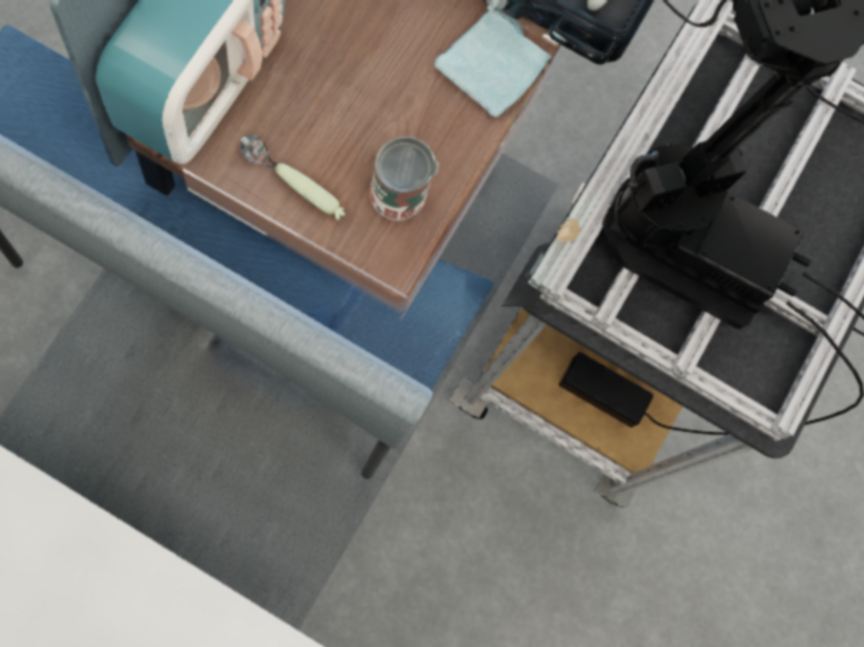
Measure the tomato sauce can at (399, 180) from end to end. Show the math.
True size ≈ 9.9 cm
Endpoints: (384, 216), (417, 139)
Apparent size = √((417 − 384)² + (216 − 139)²) = 84 px
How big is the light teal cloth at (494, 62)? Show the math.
True size ≈ 10.4 cm
Endpoints: (465, 32), (523, 93)
Apparent size = √((523 − 465)² + (93 − 32)²) = 84 px
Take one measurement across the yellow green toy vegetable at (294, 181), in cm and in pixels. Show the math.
True size ≈ 14.8 cm
Endpoints: (242, 139), (340, 217)
Apparent size = √((340 − 242)² + (217 − 139)²) = 125 px
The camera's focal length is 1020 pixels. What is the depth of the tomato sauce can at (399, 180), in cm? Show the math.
Depth = focal length × true size / apparent size = 1020 × 9.9 / 84 = 120.2 cm
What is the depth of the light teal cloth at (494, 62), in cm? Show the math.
Depth = focal length × true size / apparent size = 1020 × 10.4 / 84 = 126.3 cm
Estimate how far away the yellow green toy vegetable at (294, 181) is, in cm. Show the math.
Depth = focal length × true size / apparent size = 1020 × 14.8 / 125 = 120.8 cm
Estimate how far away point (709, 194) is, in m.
1.09
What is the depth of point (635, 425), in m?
1.65
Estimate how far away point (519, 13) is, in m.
1.25
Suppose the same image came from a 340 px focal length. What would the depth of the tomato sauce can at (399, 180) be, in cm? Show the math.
Depth = focal length × true size / apparent size = 340 × 9.9 / 84 = 40.1 cm
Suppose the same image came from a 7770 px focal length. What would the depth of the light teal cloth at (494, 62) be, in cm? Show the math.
Depth = focal length × true size / apparent size = 7770 × 10.4 / 84 = 962.0 cm
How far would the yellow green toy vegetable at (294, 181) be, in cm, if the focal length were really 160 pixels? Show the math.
Depth = focal length × true size / apparent size = 160 × 14.8 / 125 = 18.9 cm
